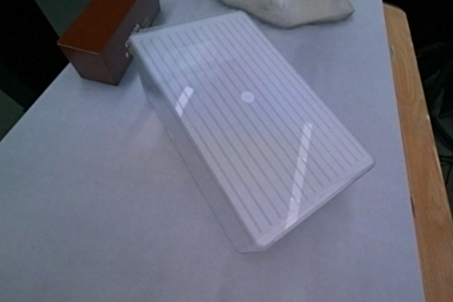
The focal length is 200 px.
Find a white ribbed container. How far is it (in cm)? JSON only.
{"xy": [285, 134], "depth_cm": 19.3}
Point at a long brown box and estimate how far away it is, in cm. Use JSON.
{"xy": [93, 38], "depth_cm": 23.1}
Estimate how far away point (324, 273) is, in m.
0.221
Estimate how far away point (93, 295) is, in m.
0.181
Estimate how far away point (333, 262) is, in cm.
22.7
